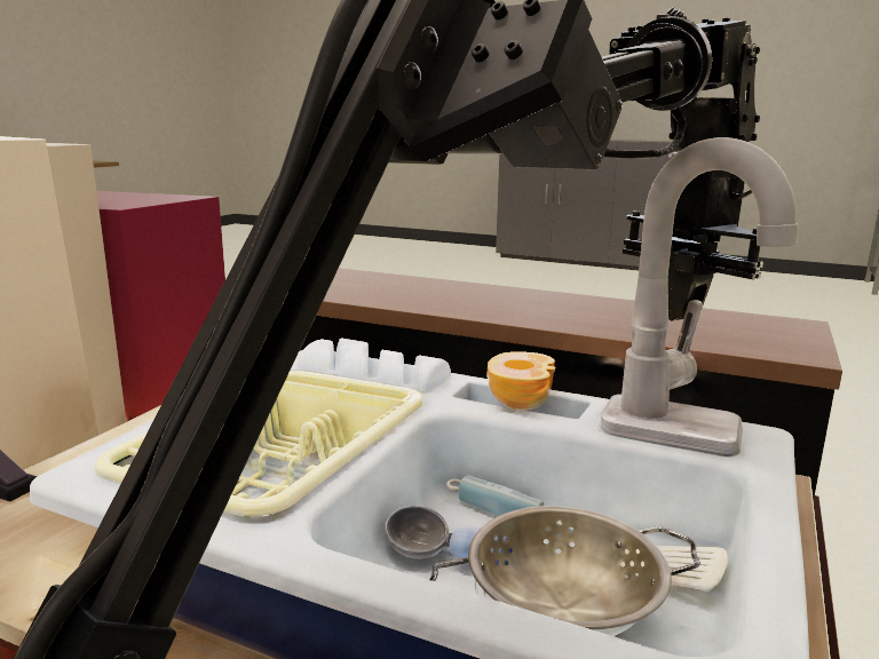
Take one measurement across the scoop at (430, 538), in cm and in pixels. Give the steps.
Actual span ≈ 3.0 cm
Opposite edges: (430, 509), (430, 557)
Apparent span = 557 − 509 = 48 px
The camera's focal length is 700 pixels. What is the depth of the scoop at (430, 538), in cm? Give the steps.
Depth = focal length × actual span / apparent span = 700 × 3.0 / 48 = 43.8 cm
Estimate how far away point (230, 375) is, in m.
0.181
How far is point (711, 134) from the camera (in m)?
0.434
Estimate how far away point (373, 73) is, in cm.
20.3
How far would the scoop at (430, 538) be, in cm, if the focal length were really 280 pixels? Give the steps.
Depth = focal length × actual span / apparent span = 280 × 3.0 / 48 = 17.5 cm
